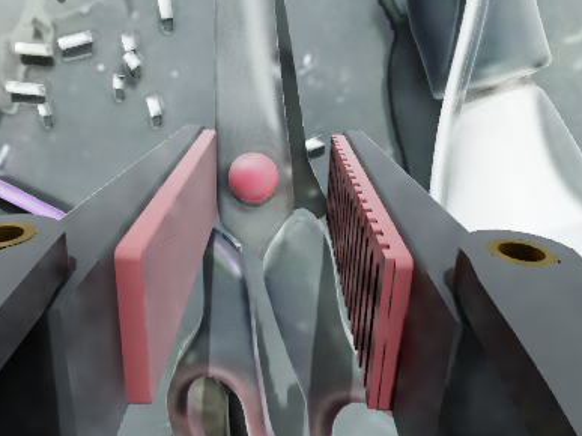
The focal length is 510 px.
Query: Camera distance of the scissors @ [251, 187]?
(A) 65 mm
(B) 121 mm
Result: (B) 121 mm
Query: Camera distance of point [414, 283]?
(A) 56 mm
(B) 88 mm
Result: (A) 56 mm
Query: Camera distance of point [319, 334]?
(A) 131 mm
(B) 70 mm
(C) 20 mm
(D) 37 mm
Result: (A) 131 mm
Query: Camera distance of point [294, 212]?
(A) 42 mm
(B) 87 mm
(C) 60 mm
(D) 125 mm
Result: (D) 125 mm
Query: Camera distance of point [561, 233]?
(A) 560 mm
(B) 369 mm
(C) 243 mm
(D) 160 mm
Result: (D) 160 mm
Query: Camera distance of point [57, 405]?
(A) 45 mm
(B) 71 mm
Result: (A) 45 mm
